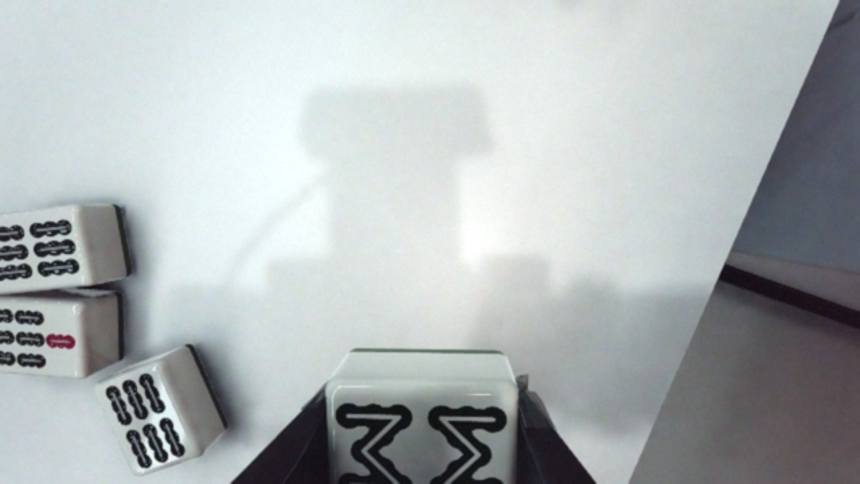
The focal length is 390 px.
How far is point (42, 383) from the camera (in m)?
0.19
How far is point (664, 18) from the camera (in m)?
0.16
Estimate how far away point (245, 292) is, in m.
0.18
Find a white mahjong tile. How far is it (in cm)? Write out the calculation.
Position in the image: (39, 239)
Opposite edges: (58, 205), (66, 287)
Size in pixels = sqrt((66 - 58)^2 + (287 - 205)^2) = 82 px
Actual size: about 3.3 cm
Distance = focal length * actual size / size in pixels = 390 * 3.3 / 82 = 15.7 cm
